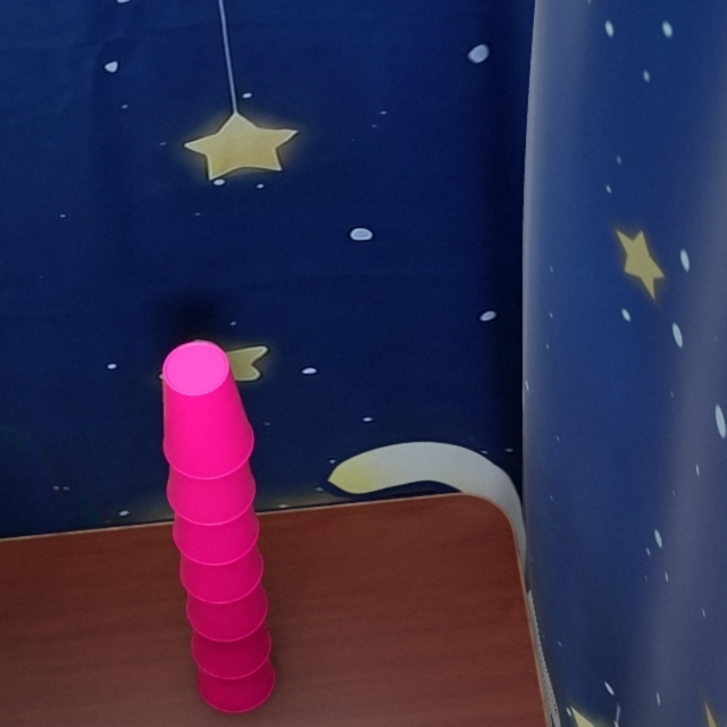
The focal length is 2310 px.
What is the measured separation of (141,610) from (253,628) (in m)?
0.17

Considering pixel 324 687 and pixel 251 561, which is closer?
pixel 251 561

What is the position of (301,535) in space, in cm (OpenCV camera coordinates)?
(-5.0, 13.8, 185.9)

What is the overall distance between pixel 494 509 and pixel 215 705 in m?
0.28

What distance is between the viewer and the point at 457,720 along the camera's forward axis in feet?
5.77

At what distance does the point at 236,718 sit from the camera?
1763 mm

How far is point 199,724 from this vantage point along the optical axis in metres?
1.76

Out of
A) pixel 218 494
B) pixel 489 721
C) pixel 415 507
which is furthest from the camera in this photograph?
pixel 415 507

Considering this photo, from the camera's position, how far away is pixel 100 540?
1.86m

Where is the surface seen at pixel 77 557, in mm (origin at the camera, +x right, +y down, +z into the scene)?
(-228, 155, 1850)

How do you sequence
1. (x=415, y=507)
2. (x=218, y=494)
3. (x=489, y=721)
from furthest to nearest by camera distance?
(x=415, y=507), (x=489, y=721), (x=218, y=494)

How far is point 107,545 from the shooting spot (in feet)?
6.09

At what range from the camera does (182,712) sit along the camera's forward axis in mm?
1767

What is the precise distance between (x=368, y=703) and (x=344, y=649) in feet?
0.17

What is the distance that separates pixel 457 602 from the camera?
5.971ft

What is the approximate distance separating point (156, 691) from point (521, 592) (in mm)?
297

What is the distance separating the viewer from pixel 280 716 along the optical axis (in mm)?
1764

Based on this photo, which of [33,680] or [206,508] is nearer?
[206,508]

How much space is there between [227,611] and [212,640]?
0.125 ft

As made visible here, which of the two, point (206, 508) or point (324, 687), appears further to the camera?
point (324, 687)

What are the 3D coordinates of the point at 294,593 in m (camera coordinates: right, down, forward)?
(-0.054, 0.182, 1.827)

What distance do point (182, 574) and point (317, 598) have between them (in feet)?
0.69

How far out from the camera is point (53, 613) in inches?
71.64
